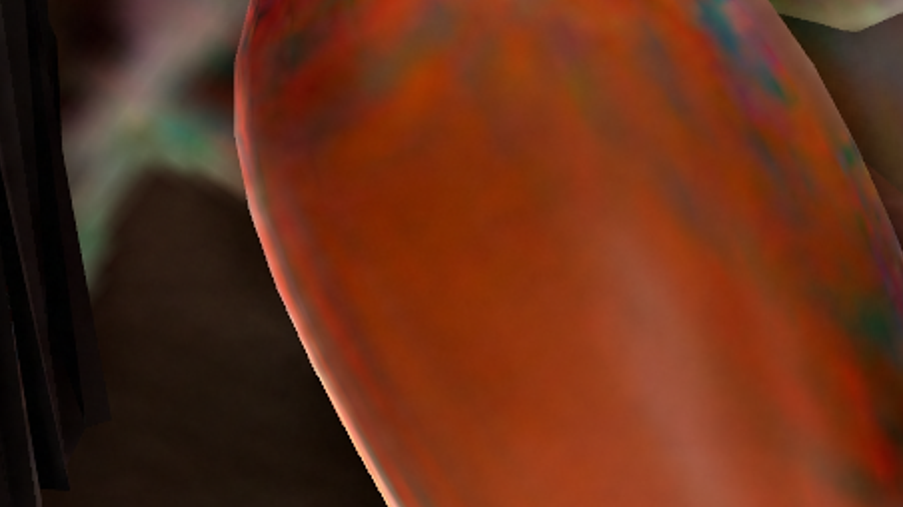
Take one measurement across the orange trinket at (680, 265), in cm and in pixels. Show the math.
True size ≈ 2.9 cm
Edges: (339, 417), (872, 180)
Size in pixels = √((872 - 339)² + (417 - 180)²) = 583 px
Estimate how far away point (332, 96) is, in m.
0.084
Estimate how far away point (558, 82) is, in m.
0.082
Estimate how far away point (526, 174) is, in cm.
8.1
